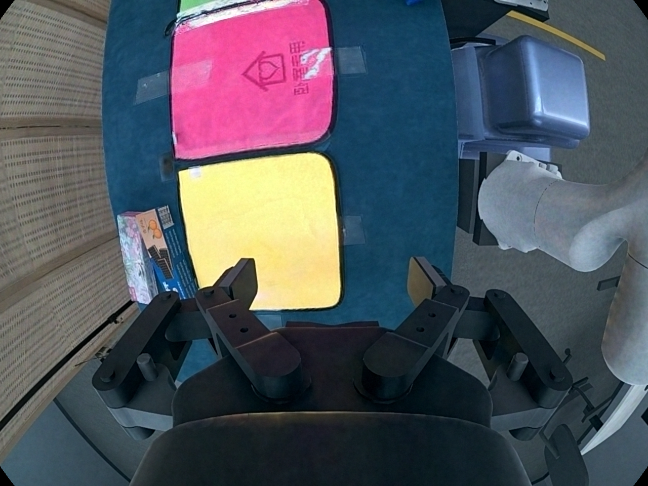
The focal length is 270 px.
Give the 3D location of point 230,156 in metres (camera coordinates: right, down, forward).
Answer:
(-0.159, -0.148, 0.428)

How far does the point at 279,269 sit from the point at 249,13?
47.9 cm

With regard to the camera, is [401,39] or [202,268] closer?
[401,39]

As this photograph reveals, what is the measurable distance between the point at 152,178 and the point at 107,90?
0.248m

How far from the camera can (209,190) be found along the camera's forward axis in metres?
0.447

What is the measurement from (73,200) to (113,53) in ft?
2.077

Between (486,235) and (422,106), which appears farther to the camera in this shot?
(486,235)

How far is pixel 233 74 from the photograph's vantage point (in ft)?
1.257

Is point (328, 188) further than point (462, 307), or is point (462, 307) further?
point (328, 188)

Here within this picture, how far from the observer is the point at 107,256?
0.994 metres

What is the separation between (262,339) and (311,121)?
40.9 cm

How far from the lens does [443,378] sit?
5.9 cm

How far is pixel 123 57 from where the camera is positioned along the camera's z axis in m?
0.362

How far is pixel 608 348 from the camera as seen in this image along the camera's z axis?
0.150 meters

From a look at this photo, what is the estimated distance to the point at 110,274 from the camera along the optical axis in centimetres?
102.3

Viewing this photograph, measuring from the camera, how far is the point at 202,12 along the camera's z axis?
34.2cm

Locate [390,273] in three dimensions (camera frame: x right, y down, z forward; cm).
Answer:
(12.3, 5.6, 49.0)
